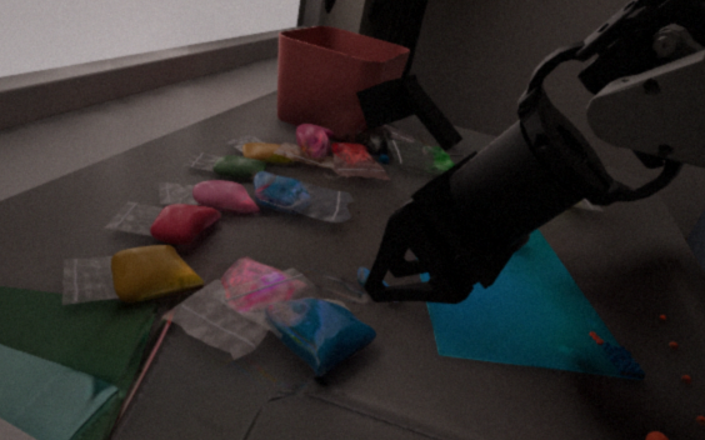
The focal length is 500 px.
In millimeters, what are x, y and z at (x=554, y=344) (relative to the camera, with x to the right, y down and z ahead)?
(148, 91, 367)

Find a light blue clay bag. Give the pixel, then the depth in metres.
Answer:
(280, 199), 0.453 metres

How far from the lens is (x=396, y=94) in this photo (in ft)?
1.003

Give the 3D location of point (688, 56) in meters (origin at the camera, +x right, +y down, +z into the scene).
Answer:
(0.131, -0.063, 0.194)

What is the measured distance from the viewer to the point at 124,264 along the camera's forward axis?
334 millimetres

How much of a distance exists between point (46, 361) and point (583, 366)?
33.4 centimetres

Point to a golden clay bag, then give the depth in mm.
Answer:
(148, 279), 324 mm

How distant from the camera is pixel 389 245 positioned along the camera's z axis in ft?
1.048

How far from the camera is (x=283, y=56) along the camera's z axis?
0.631 meters

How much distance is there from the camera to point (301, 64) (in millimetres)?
624

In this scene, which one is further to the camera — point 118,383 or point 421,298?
point 421,298

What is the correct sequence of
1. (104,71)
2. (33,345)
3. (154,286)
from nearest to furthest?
(33,345)
(154,286)
(104,71)

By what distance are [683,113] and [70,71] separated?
620 millimetres

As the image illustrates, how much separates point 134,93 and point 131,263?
1.404 feet

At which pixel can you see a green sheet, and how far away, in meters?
(18,313), 0.296 meters

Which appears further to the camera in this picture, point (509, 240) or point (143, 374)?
point (509, 240)

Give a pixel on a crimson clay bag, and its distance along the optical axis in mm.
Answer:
(175, 225), 381 mm

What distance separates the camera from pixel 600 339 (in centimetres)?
37.8

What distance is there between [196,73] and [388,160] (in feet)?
1.258

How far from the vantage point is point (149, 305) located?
323 millimetres

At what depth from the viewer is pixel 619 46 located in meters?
0.223
